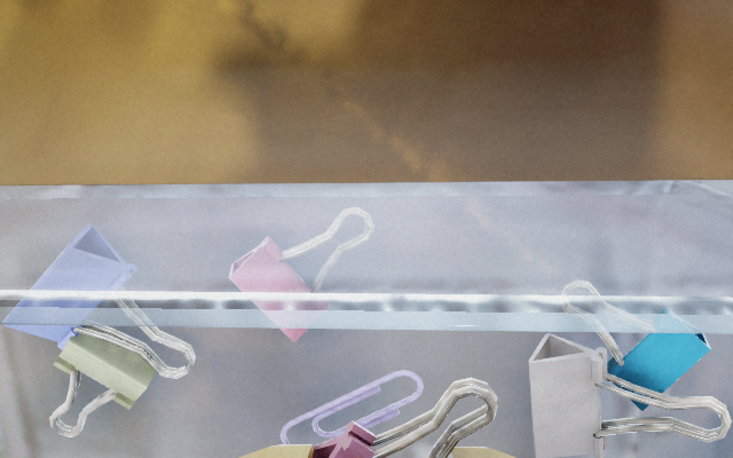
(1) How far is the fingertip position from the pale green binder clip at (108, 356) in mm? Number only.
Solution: 57
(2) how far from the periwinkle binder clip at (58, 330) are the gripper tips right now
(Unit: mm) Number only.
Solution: 63
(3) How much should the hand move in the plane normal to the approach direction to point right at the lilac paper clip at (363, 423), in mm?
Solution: left: 2 / down: 23
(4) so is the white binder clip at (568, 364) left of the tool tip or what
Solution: No.
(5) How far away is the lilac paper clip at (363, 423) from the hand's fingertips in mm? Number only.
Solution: 41
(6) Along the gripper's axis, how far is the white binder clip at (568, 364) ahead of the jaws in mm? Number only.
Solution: 28
